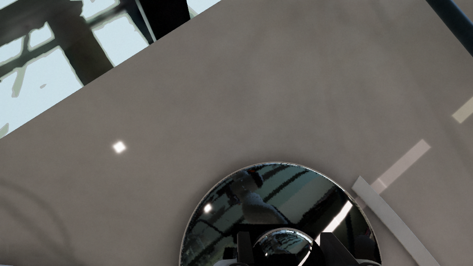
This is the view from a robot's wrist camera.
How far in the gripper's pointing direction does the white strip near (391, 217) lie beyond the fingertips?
About 3.8 centimetres
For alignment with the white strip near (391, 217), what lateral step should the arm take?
Right 8.6 centimetres
